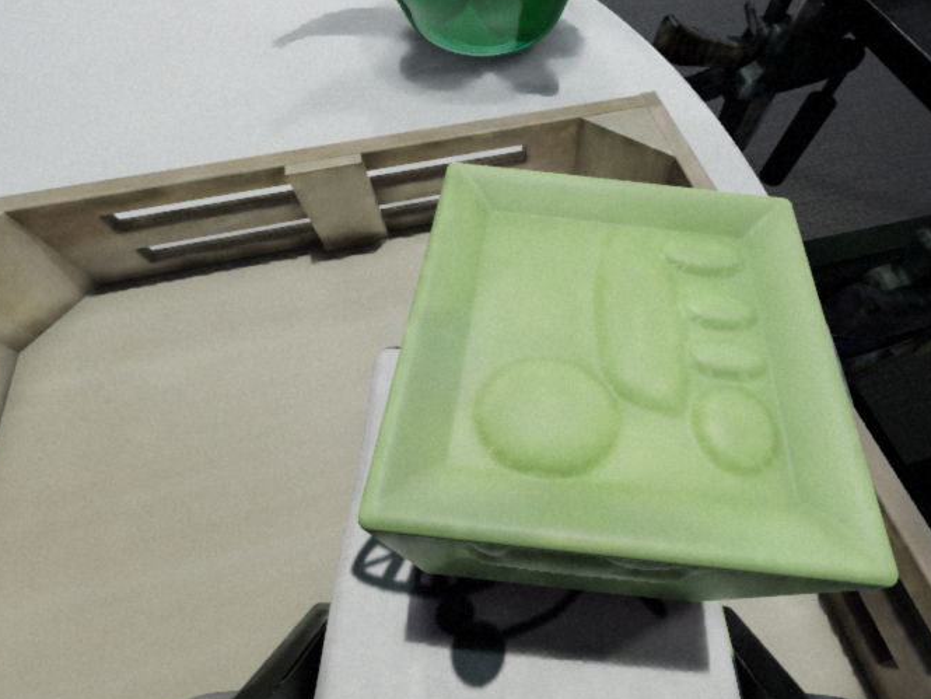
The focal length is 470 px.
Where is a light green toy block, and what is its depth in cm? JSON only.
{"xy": [676, 402], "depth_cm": 5.6}
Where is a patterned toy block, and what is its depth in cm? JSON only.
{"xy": [483, 643], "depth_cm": 8.6}
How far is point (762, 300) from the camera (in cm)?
6.5
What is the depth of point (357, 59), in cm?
30.8
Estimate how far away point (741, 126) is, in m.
0.40
